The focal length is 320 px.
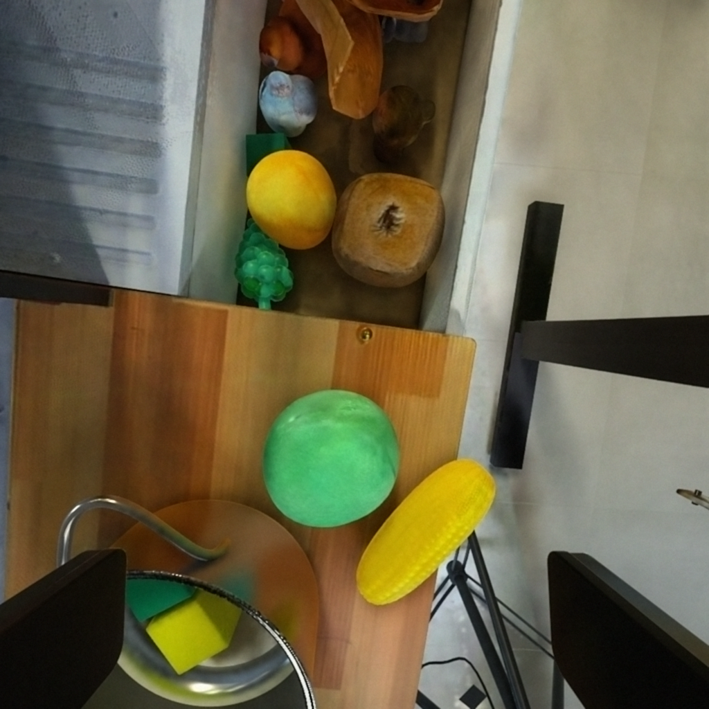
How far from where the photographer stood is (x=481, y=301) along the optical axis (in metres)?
0.744

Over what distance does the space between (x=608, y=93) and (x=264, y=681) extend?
1118mm

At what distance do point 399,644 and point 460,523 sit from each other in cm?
10.5

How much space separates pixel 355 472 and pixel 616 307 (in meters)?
0.900

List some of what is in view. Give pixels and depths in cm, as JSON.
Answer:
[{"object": "long yellow toy", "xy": [441, 532], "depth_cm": 15.1}, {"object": "rounded brown toy", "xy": [405, 228], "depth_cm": 19.5}, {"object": "round yellow toy", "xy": [308, 196], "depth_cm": 20.1}, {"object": "light blue toy", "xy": [294, 93], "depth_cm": 21.3}, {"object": "tripod stand", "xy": [507, 683], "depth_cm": 49.8}, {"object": "round green toy", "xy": [355, 459], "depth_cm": 11.8}]

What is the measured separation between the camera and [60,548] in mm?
122

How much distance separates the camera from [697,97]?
2.329 feet

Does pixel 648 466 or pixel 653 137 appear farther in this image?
pixel 648 466

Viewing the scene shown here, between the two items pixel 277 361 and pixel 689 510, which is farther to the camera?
pixel 689 510

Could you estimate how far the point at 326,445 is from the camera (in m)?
0.117

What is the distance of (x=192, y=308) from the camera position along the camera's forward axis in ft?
0.558

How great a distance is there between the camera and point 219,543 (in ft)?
0.453

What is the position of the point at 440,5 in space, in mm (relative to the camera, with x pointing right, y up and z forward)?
(51, 207, 188)

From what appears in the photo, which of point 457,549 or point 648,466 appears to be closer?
point 457,549

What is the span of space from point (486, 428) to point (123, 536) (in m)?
0.762

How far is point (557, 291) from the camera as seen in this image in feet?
2.445

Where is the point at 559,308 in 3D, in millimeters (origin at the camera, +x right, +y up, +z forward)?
(485, 109, 749)

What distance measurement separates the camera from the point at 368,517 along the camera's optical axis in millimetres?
183
